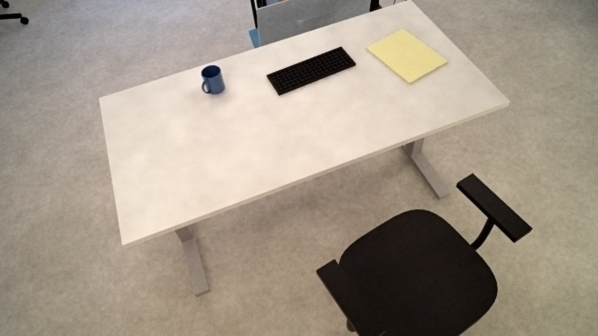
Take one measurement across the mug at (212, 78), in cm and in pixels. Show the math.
Actual span: about 12.0 cm
Endpoints: (212, 65), (213, 95)
Span in the image = sqrt((213 - 212)^2 + (95 - 65)^2) = 30 px
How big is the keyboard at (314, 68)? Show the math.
Actual span: about 35.7 cm
Endpoints: (272, 85), (348, 55)
Span in the image = sqrt((348 - 272)^2 + (85 - 55)^2) = 82 px
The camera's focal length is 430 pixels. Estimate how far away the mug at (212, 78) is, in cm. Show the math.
Distance = focal length * actual span / span in the image = 430 * 12.0 / 30 = 172.0 cm
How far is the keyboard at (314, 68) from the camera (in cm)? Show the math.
Distance = focal length * actual span / span in the image = 430 * 35.7 / 82 = 187.2 cm
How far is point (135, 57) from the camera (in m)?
3.13
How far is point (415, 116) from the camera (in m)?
1.65
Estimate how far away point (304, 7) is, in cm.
210.1
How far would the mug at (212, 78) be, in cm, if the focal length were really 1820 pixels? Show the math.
Distance = focal length * actual span / span in the image = 1820 * 12.0 / 30 = 728.0 cm
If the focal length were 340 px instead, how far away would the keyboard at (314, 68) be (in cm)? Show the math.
Distance = focal length * actual span / span in the image = 340 * 35.7 / 82 = 148.0 cm
